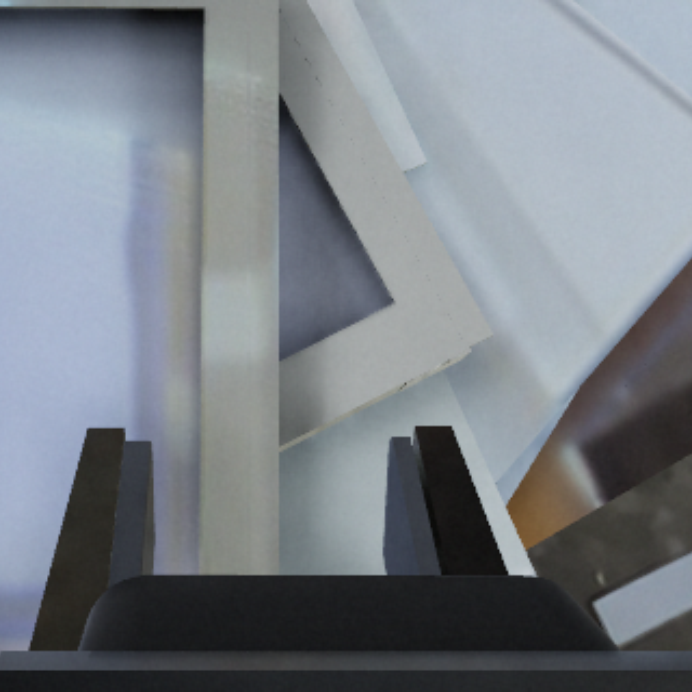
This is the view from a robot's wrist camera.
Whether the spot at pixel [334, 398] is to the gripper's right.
yes
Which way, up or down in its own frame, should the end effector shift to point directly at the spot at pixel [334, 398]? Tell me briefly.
It's down in the gripper's frame.
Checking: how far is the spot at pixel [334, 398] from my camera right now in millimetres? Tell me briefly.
Close to 223 millimeters.
